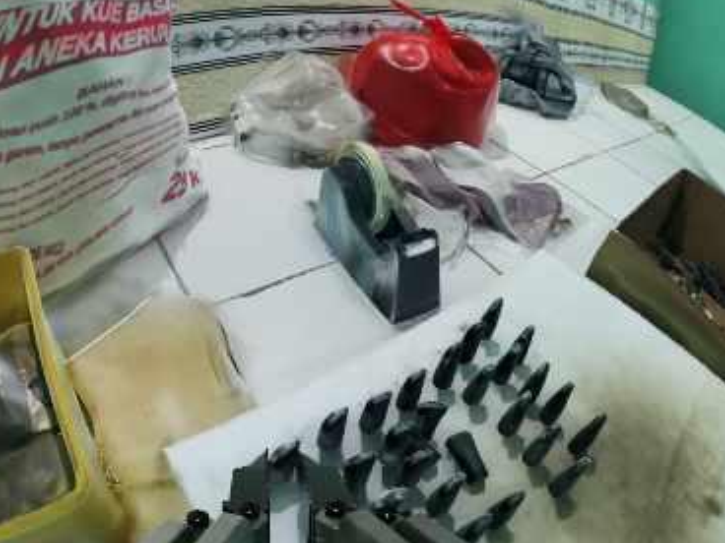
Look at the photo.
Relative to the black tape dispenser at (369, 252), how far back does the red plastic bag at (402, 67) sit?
roughly 8.4 inches
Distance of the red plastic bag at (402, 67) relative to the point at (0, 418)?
roughly 25.8 inches
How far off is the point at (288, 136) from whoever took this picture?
roughly 22.9 inches
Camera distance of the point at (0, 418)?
roughly 7.6 inches
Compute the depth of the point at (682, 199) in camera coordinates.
roughly 21.8 inches
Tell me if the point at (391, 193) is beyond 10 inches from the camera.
yep
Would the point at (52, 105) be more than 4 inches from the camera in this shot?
yep
